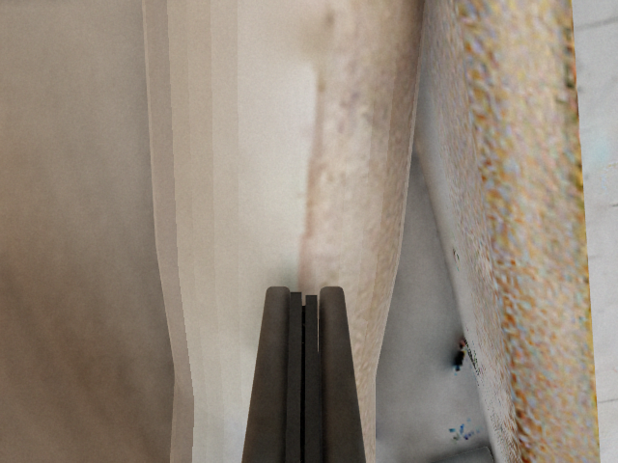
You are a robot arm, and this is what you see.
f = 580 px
What depth would a depth sensor at the camera report for the point at (329, 417), in cm? Leave out the unit.
8.2
how far away is the point at (349, 395) from the point at (575, 451)
Measure in cm. Leave out the unit.
7.3
What is the depth value of the point at (508, 363), in cm? Leave out the unit.
12.0
Find the depth of the point at (128, 422). Measure in cm. Leave out the unit.
19.3
